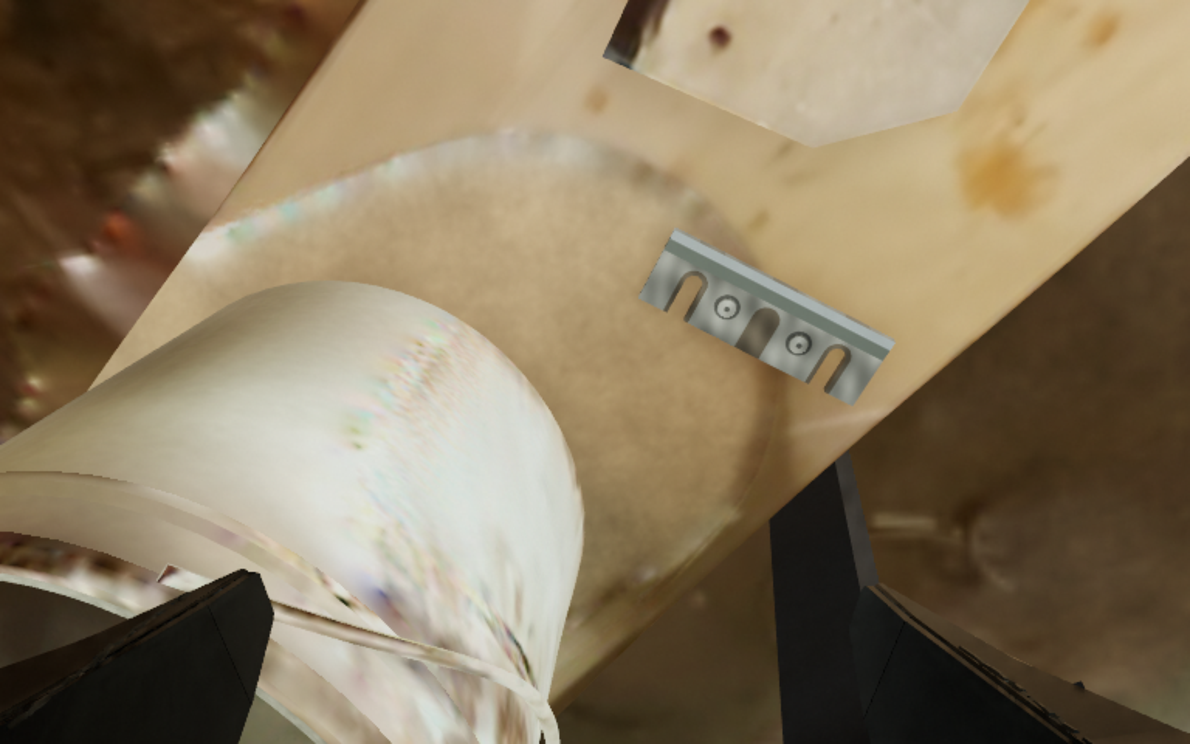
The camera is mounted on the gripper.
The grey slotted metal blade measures 1.1in across.
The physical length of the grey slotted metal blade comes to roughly 3.3in.
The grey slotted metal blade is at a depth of 13.7in.
